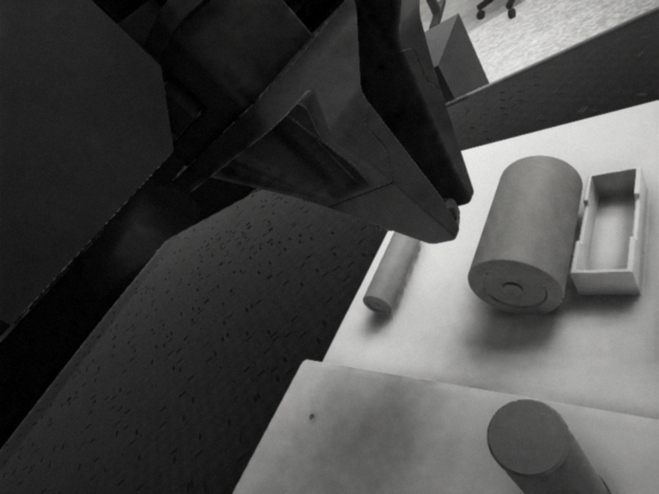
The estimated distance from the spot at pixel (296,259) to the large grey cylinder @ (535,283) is twenty centimetres.
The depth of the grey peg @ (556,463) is eight centimetres.
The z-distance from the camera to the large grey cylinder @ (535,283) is fifteen centimetres.
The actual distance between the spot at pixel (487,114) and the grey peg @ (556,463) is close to twenty-seven centimetres.
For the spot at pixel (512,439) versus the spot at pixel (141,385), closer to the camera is the spot at pixel (512,439).
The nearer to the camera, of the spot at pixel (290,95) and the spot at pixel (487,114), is the spot at pixel (290,95).
